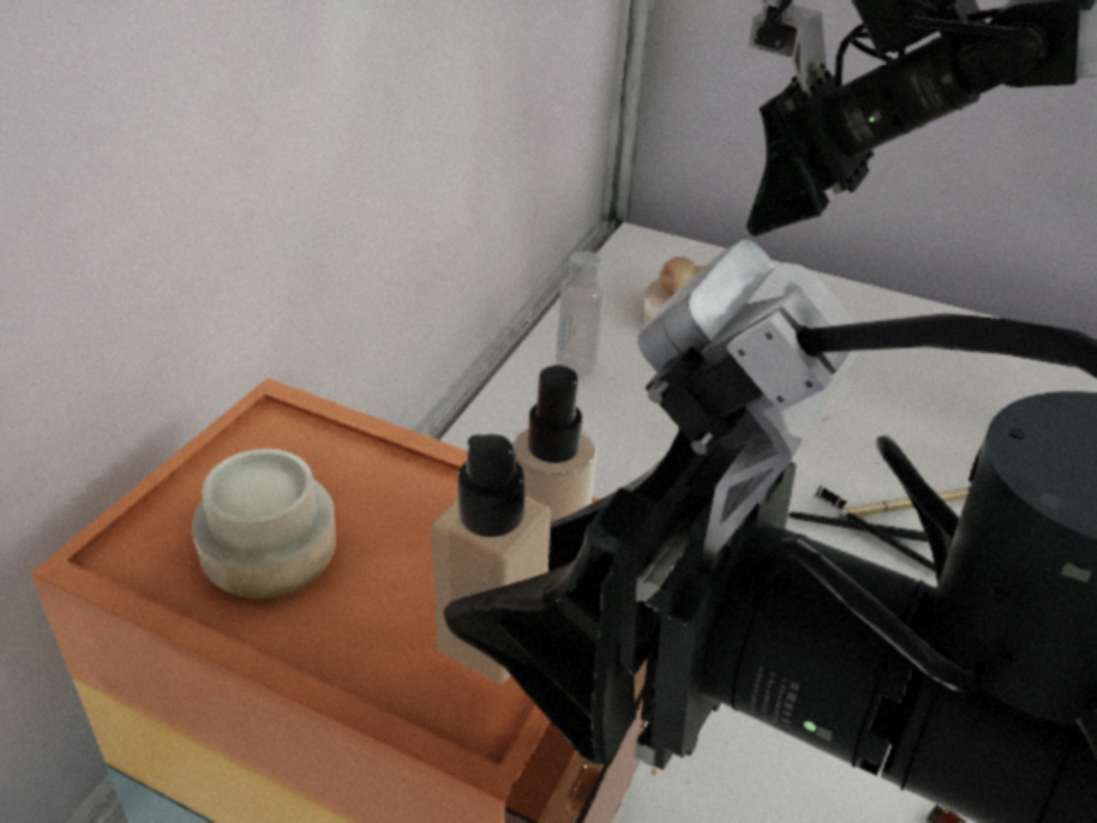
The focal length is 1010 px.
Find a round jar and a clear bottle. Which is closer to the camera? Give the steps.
Round jar: at (244, 499), depth ≈ 43.0 cm
Clear bottle: at (585, 333), depth ≈ 90.6 cm
Depths: 43.0 < 90.6
Closer to the camera: round jar
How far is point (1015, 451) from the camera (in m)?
0.228
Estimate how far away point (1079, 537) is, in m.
0.207
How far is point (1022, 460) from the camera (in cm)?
22.5
